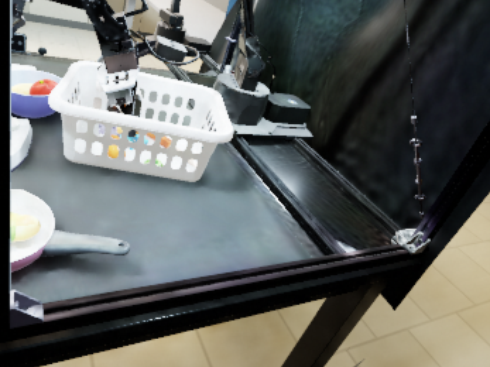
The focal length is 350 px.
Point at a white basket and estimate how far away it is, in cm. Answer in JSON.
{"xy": [189, 141], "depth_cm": 53.9}
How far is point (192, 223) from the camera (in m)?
0.509
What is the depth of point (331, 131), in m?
0.772
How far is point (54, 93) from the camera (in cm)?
50.2
